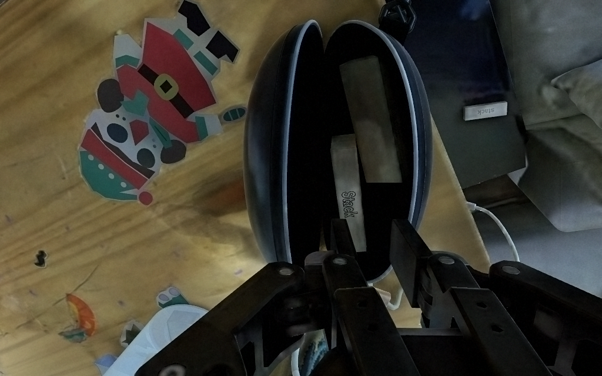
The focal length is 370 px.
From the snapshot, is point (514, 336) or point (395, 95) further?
point (395, 95)

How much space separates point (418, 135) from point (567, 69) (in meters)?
0.736

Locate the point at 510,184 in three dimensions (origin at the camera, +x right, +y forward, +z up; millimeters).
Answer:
(585, 1024, 11)

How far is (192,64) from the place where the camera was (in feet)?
0.785

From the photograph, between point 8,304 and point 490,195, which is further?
point 490,195

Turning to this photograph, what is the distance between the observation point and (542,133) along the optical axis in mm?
745

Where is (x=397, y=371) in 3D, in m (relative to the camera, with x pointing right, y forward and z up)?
(0.019, 0.072, -0.036)

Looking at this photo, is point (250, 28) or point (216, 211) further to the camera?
point (216, 211)

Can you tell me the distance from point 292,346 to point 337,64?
0.166 m

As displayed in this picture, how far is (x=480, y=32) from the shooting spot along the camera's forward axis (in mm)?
677

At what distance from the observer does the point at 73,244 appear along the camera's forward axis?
1.054 feet

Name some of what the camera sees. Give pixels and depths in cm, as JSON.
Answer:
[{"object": "charging cord", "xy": [471, 206], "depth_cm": 40.1}, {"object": "wooden block", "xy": [349, 190], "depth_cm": 22.5}, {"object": "small white box", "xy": [501, 111], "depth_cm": 71.6}]

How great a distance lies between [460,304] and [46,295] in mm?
395

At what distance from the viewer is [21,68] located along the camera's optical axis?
25.9 centimetres

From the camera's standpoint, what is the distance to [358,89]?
0.210 m

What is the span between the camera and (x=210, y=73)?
0.787 feet

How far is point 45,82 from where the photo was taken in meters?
0.260

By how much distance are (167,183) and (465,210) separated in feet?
0.714
